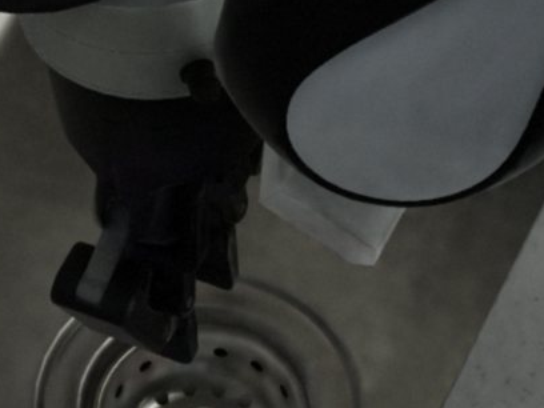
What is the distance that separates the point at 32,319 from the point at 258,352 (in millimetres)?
86

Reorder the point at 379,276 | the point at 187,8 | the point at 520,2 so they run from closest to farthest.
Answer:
1. the point at 520,2
2. the point at 187,8
3. the point at 379,276

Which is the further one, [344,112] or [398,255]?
[398,255]

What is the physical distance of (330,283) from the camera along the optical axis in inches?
46.86

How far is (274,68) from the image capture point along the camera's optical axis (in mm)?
818

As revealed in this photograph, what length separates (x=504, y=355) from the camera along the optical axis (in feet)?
3.27

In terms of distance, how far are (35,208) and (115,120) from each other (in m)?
0.23

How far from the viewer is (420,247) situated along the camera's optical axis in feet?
3.94

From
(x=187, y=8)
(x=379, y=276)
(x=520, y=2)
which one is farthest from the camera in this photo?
(x=379, y=276)

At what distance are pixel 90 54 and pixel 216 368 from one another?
27.6cm

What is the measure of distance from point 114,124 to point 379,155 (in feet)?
0.59

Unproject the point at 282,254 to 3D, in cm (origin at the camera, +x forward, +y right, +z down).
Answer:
(119.7, 0.4, 1.9)

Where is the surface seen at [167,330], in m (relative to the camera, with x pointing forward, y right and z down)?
(1.068, -0.036, 0.043)

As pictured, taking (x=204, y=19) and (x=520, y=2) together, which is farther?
(x=204, y=19)

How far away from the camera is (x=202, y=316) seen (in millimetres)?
1186

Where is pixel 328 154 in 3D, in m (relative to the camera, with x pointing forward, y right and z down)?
(0.830, 0.015, -0.013)

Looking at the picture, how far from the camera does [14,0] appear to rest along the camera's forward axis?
0.92 m

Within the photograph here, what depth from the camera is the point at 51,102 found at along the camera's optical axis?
1.23 metres

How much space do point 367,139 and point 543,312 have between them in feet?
0.66

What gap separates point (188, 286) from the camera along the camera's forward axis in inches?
42.42

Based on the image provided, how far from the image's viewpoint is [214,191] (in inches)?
42.80

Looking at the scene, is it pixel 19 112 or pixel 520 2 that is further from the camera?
pixel 19 112
